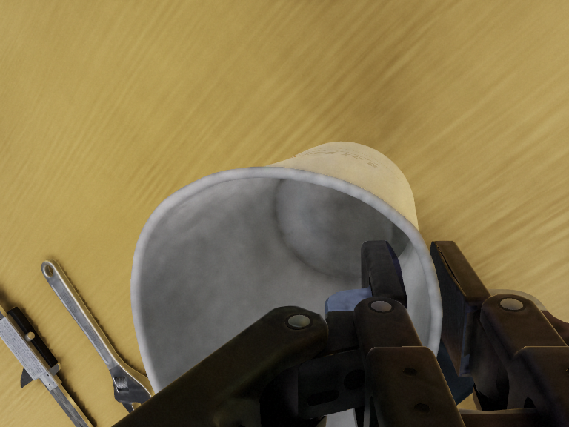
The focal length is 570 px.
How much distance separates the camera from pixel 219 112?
0.332m

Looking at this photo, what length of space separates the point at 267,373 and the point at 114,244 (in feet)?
1.070

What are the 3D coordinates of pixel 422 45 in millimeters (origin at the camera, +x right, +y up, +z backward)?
(64, 78, -268)

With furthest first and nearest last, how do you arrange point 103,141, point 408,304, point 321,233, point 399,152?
point 103,141, point 399,152, point 321,233, point 408,304

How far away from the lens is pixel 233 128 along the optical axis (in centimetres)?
33.1

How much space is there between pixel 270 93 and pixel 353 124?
0.051 m

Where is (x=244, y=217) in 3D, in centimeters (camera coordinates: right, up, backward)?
(-1.5, -0.2, -21.9)

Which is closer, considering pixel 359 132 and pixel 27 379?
pixel 359 132

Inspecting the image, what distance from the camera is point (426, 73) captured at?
0.889 feet

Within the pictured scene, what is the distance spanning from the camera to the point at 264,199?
236mm

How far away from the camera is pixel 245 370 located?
104 mm

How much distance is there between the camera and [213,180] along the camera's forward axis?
0.460 ft

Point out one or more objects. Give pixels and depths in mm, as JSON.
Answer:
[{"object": "metal caliper", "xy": [27, 351], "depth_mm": 483}, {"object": "silver adjustable wrench", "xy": [136, 388], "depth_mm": 437}]

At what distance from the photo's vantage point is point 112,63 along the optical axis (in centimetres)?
35.7

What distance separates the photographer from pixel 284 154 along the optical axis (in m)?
0.321

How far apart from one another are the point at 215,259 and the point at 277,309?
0.262 feet

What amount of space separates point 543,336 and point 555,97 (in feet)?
0.557

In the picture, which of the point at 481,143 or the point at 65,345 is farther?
the point at 65,345
